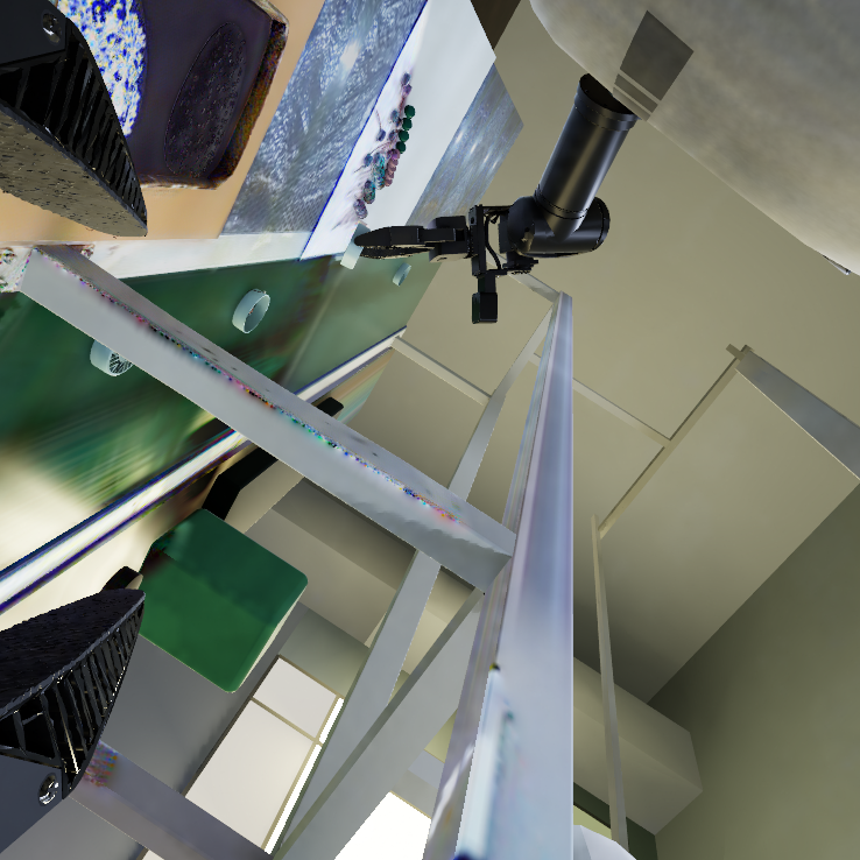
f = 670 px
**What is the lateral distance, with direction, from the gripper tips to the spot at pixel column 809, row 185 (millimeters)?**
231 mm to the right

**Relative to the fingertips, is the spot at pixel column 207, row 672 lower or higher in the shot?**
lower

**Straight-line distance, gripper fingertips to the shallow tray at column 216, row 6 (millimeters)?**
444 mm

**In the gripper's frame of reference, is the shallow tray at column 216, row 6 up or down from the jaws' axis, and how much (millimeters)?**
307 mm up

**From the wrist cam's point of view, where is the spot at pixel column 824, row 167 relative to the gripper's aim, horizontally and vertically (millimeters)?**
227 mm to the right; 98 mm up

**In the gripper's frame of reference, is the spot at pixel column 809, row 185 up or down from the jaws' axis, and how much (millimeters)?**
97 mm up

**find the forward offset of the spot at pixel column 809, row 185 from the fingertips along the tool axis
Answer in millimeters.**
112 mm

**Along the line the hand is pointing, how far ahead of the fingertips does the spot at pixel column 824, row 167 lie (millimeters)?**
92 mm

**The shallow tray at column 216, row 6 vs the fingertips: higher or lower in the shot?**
higher

